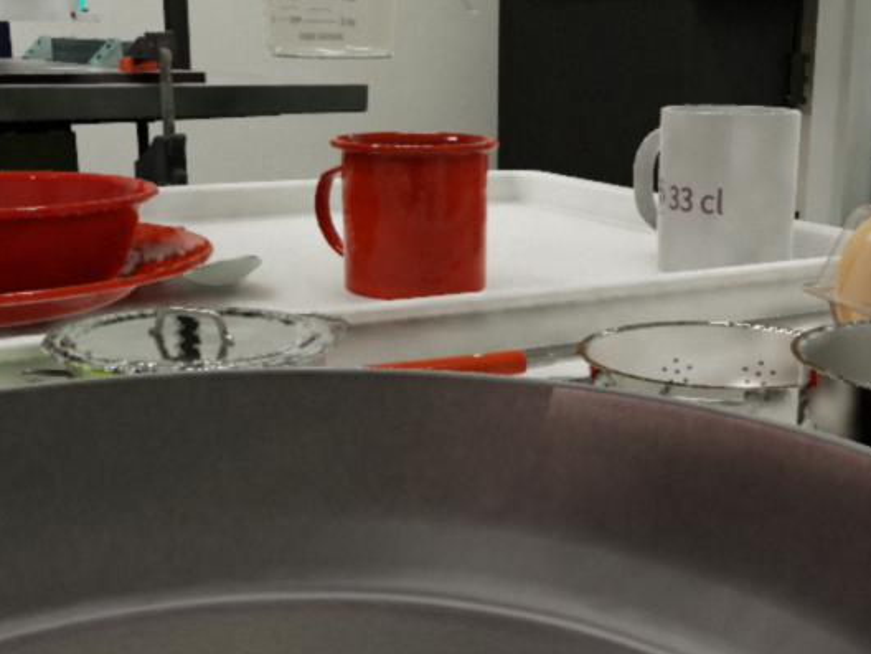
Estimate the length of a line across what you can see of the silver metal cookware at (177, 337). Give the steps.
True size ≈ 9.8 cm
Edges: (41, 344), (333, 331)
Size in the image = √((333 - 41)² + (344 - 331)²) = 292 px
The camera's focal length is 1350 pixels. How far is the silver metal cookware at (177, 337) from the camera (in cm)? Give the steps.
Distance from the camera = focal length × true size / size in the image = 1350 × 9.8 / 292 = 45.3 cm
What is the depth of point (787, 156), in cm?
77.1
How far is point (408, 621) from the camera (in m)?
0.334
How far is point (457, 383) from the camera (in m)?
0.363
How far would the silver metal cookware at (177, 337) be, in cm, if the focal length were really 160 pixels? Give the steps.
Distance from the camera = focal length × true size / size in the image = 160 × 9.8 / 292 = 5.4 cm
